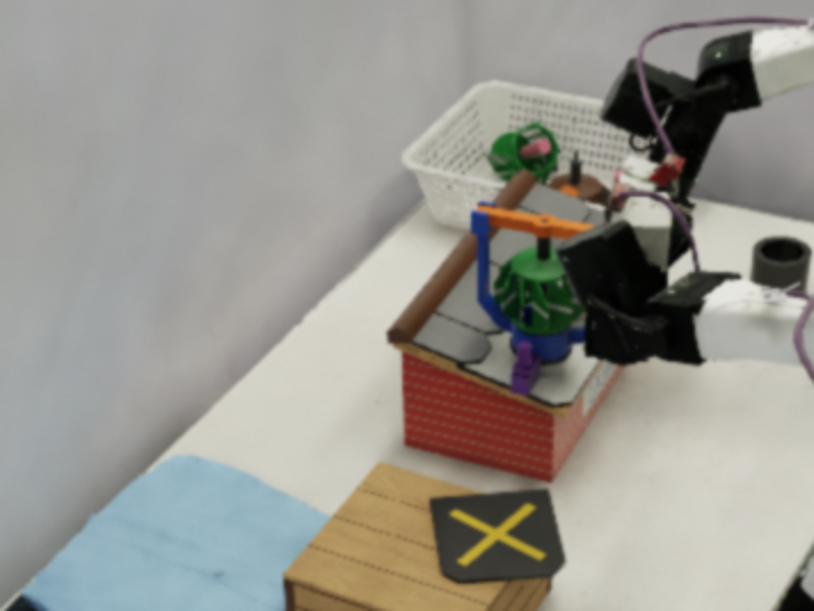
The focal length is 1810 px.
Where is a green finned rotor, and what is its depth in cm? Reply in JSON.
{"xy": [549, 310], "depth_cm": 190.8}
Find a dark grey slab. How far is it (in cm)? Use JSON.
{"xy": [465, 550], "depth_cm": 178.3}
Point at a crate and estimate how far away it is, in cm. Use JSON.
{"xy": [398, 596], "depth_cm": 174.7}
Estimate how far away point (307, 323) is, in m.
2.302
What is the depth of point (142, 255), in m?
2.030
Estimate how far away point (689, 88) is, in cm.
197.0
